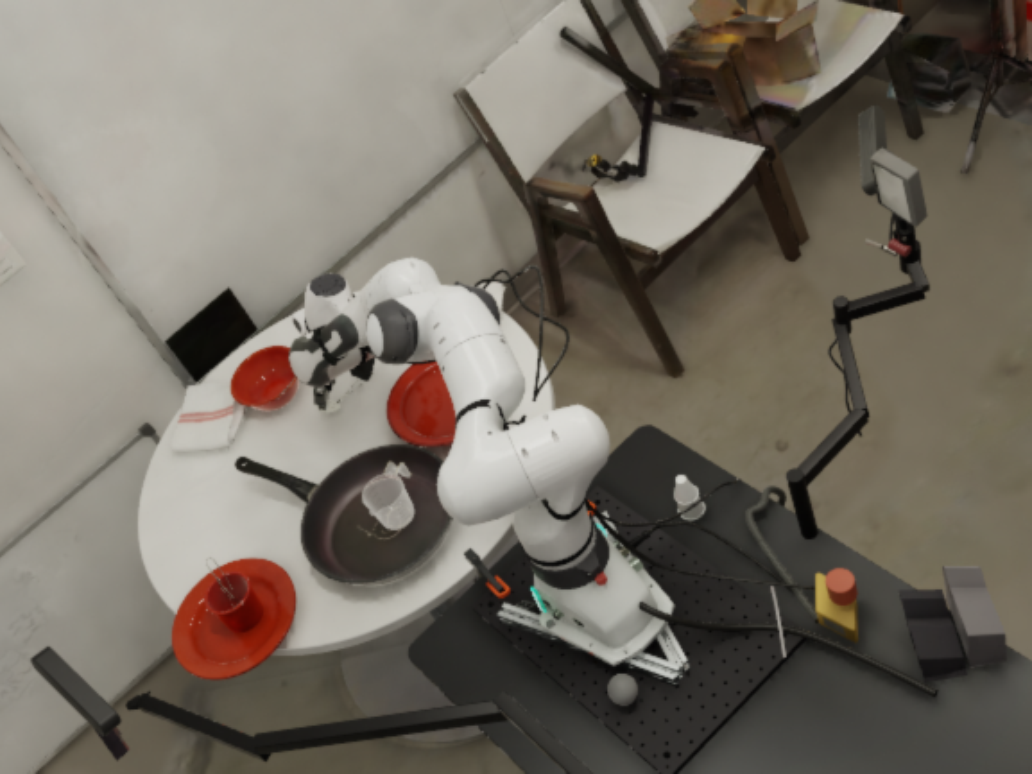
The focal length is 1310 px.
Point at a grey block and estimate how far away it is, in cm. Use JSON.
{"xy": [977, 613], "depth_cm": 180.3}
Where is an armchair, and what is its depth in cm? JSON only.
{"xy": [549, 110], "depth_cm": 341.9}
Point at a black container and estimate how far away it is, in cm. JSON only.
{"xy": [930, 619], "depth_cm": 186.2}
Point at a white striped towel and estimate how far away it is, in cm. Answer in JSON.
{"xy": [201, 427], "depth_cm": 285.0}
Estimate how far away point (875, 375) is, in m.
3.195
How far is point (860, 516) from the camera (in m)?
2.964
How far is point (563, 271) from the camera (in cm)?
384.0
